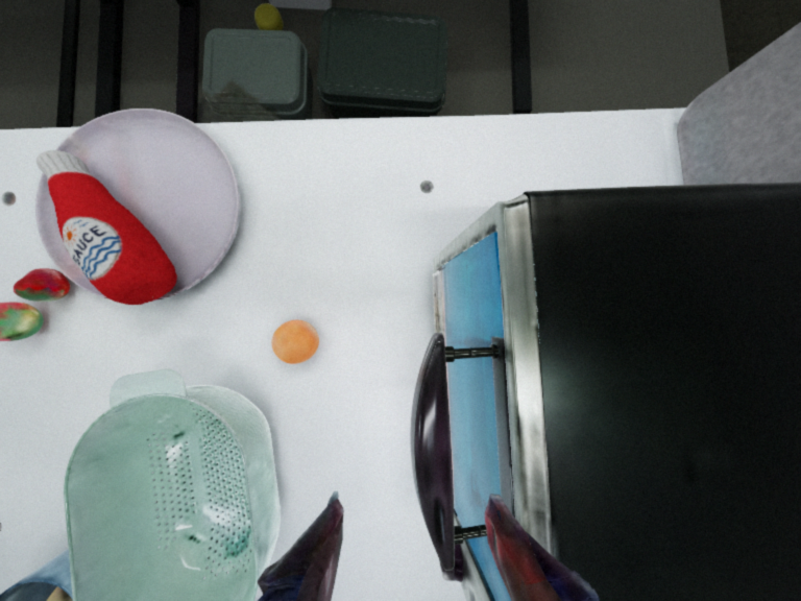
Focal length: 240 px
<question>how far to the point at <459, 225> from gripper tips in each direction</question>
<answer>8.2 centimeters right, then 21.5 centimeters up, then 24.8 centimeters forward</answer>
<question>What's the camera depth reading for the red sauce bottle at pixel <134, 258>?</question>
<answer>28.0 centimeters</answer>
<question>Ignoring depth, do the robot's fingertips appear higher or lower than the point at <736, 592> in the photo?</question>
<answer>higher</answer>
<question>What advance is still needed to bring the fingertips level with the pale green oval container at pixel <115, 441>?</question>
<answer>17.7 centimeters</answer>
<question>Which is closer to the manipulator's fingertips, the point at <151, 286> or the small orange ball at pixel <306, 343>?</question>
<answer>the small orange ball at pixel <306, 343></answer>
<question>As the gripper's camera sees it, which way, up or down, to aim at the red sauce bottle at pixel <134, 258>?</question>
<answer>up</answer>
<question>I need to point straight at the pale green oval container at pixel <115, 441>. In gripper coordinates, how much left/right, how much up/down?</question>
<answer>33.0 centimeters left, then 6.2 centimeters down</answer>
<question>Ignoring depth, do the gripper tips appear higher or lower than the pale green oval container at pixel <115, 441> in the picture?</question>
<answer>lower</answer>
